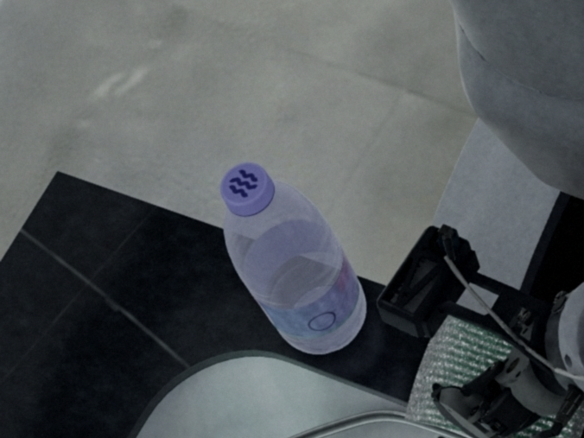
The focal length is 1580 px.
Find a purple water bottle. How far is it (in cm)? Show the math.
Location: (269, 249)
Endpoints: (254, 297), (339, 241)
Size in the image = √((339 − 254)² + (297 − 241)²) = 102 px
True size ≈ 7.1 cm
Distance from the camera = focal length × true size / size in the image = 1580 × 7.1 / 102 = 110.0 cm
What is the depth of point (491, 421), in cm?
103.3
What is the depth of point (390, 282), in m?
1.00
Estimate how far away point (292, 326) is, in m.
1.12
